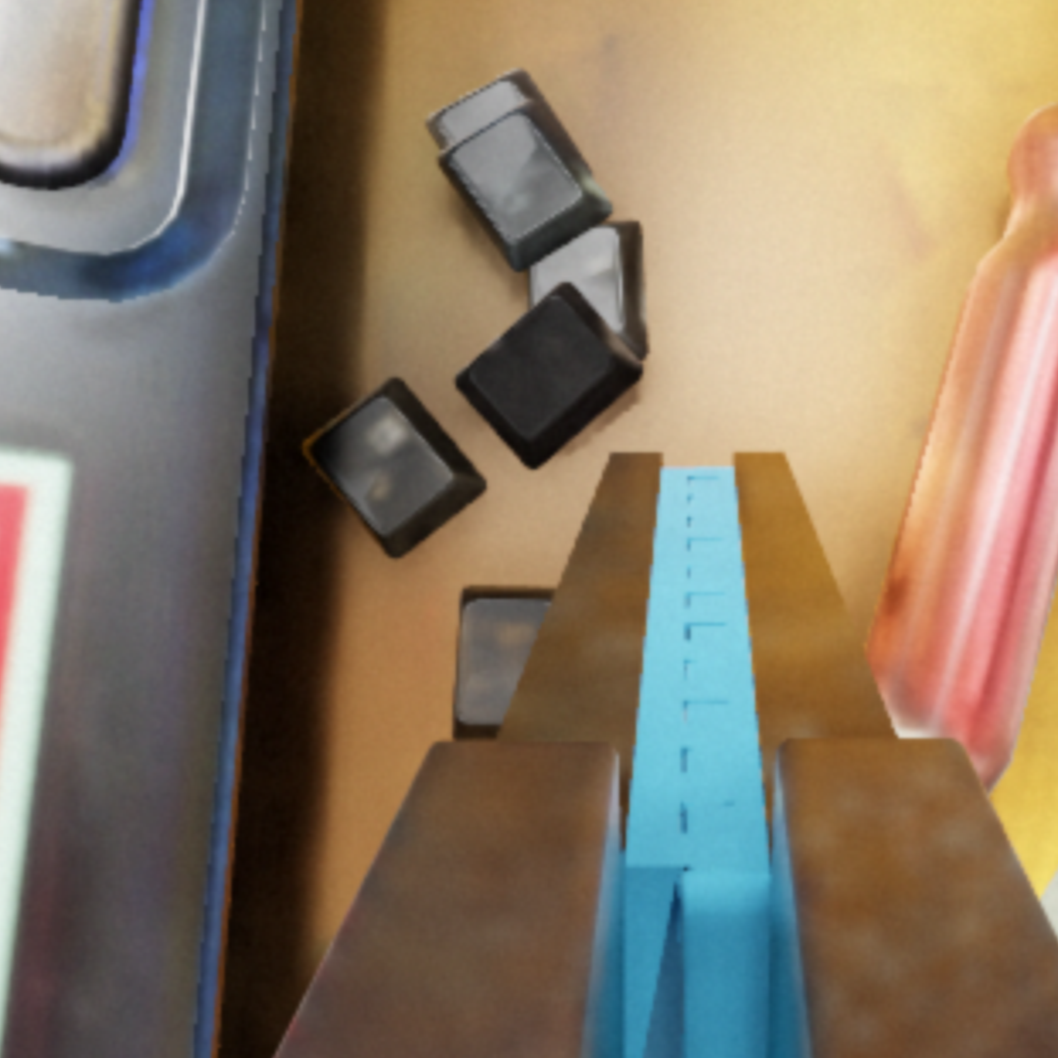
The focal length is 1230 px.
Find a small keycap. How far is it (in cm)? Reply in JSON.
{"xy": [409, 457], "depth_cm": 10.6}
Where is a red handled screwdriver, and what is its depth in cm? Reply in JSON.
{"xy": [978, 440], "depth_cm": 9.7}
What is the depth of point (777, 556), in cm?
6.7
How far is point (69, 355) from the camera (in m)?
0.08
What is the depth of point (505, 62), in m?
0.12
